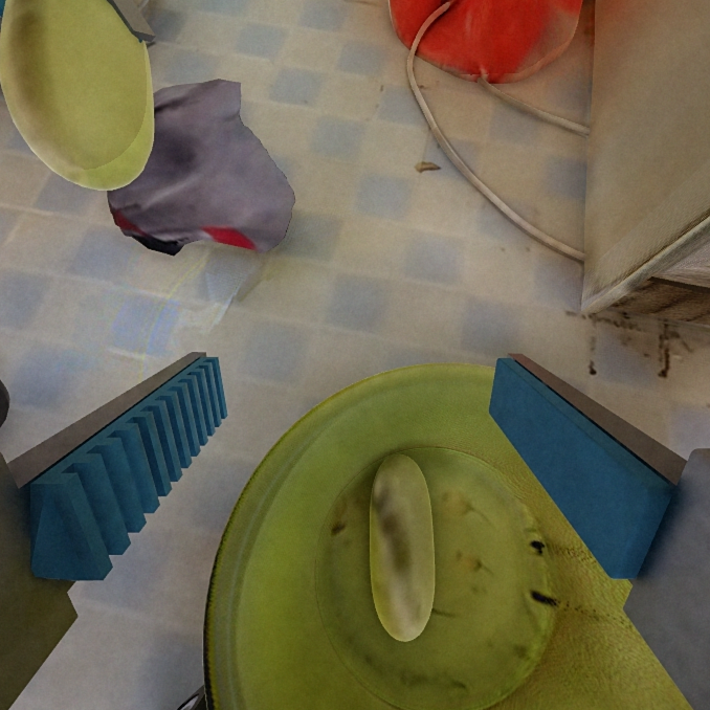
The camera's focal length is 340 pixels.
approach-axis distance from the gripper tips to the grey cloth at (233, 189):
324 millimetres
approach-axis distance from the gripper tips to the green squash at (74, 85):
58 millimetres
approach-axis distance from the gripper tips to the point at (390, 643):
104 millimetres
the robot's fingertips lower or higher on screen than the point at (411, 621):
higher
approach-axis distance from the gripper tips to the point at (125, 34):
97 millimetres
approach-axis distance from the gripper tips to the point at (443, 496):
176 millimetres
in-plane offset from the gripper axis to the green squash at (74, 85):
left: 90 millimetres / up: 80 millimetres
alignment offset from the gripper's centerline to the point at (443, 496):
right: 78 millimetres / down: 193 millimetres
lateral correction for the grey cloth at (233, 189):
left
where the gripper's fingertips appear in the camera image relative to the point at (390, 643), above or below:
above
